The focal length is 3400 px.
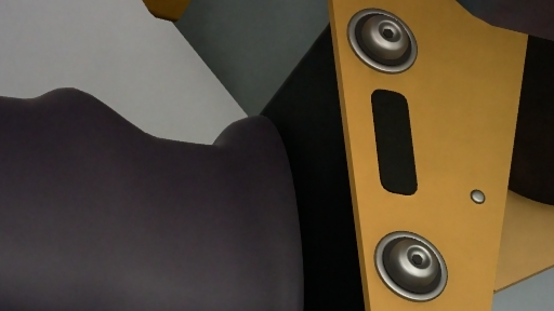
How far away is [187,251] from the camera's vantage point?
17.08 inches

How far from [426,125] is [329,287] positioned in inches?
0.99

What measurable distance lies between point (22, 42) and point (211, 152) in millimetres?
66

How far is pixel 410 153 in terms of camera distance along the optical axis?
1.433 feet

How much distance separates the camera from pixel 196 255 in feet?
1.425

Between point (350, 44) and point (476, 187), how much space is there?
0.025 metres

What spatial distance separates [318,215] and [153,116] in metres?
0.072

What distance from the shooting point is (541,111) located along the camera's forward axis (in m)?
0.508

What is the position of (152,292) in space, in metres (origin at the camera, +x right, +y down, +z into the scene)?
(-0.016, 0.017, 0.429)

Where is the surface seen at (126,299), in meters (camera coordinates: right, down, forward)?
(-0.019, 0.018, 0.428)

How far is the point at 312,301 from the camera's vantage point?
0.439m

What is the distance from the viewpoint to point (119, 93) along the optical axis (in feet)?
1.666

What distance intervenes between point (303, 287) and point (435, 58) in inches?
1.41

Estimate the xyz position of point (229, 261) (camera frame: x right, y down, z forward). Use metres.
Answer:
(-0.006, 0.014, 0.436)

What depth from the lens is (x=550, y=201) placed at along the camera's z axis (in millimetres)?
523

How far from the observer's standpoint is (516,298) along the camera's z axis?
51.7 cm

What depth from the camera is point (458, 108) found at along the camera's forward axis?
1.460 feet

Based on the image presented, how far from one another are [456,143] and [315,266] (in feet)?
0.080
